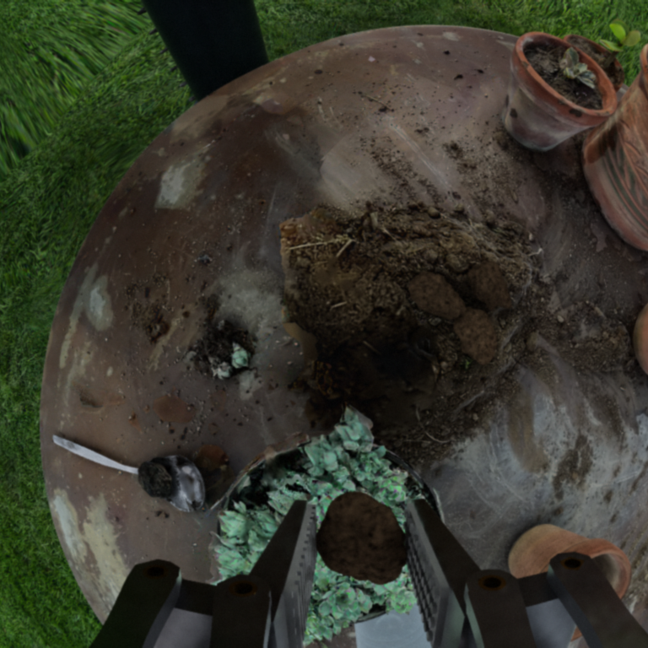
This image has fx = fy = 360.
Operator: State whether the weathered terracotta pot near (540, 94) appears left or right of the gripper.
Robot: Should be right.
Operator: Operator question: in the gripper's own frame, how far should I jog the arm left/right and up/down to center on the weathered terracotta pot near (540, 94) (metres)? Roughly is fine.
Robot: It's 0.16 meters to the right and 0.28 meters up.
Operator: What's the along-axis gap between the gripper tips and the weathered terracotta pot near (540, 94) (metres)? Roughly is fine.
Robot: Roughly 0.10 meters ahead of the tips.
